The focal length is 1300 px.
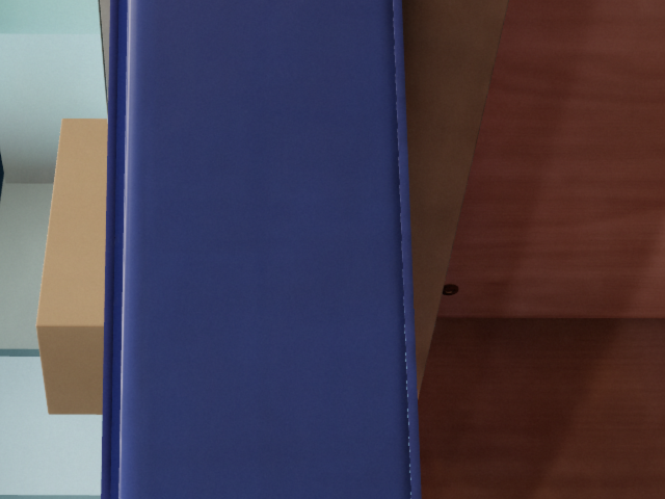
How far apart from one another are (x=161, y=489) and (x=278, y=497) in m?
0.014

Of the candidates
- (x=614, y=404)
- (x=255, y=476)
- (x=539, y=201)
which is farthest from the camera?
(x=614, y=404)

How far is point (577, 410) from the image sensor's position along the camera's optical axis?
0.900 m

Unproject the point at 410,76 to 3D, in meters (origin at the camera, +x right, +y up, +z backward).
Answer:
(0.012, 0.027, -0.202)

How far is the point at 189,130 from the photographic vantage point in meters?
0.163

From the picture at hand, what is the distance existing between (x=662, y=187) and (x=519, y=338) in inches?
6.17

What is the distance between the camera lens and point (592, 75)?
2.487ft

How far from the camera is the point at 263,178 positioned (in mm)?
163

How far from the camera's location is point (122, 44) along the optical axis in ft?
0.578

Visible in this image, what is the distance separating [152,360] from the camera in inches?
6.14

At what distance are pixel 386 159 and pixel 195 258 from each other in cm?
2.8

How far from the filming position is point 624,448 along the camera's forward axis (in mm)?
884

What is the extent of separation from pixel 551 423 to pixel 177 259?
75.9 cm

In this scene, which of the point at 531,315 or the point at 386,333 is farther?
the point at 531,315

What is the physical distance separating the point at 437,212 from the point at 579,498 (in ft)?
2.185

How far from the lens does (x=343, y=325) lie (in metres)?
0.161

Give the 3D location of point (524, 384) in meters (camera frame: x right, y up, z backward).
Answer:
(0.129, -0.091, -0.909)

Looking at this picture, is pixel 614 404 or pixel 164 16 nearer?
pixel 164 16

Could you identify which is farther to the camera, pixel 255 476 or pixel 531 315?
pixel 531 315

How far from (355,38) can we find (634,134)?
65.6 cm

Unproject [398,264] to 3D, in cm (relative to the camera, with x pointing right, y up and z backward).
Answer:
(0.8, -0.2, -16.4)

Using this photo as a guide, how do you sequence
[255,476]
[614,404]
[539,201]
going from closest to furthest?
1. [255,476]
2. [539,201]
3. [614,404]

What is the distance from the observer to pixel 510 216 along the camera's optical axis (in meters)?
0.854
